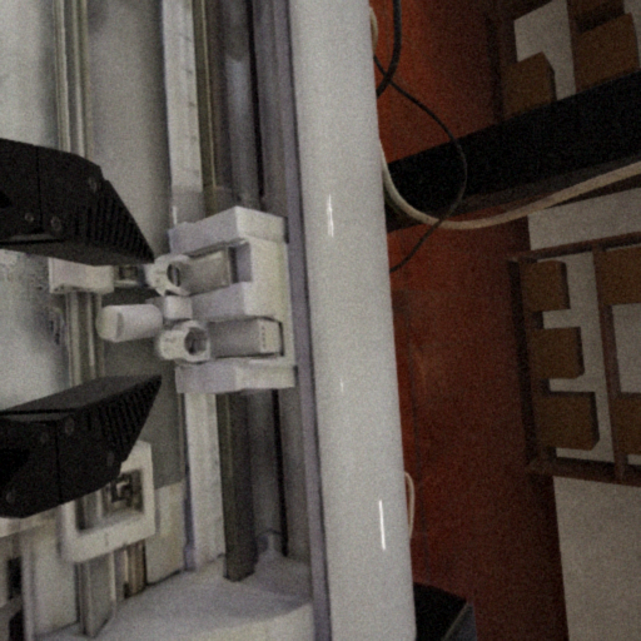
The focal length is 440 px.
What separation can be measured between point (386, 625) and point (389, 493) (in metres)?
0.068

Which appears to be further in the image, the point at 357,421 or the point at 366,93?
the point at 366,93

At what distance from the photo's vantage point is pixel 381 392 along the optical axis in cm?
25.9

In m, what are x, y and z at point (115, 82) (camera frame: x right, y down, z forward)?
(-0.122, -0.142, 0.262)

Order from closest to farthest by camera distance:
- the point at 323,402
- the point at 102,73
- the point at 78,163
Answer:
the point at 78,163
the point at 323,402
the point at 102,73

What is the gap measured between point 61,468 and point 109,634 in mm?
143

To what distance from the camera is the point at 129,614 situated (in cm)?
22.7

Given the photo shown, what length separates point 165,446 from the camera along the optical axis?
0.875 ft

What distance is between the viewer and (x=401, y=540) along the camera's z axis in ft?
0.875

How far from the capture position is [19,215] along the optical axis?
11.0cm

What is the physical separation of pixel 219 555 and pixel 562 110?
47.3 cm

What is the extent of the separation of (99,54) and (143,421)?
0.218m

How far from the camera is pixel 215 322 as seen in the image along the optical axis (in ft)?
0.840

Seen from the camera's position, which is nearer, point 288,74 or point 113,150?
point 288,74

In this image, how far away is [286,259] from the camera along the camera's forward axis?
10.04 inches

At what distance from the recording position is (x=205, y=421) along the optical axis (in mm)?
281

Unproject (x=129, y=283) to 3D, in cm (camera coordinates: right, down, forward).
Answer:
(-10.4, -2.0, 24.0)
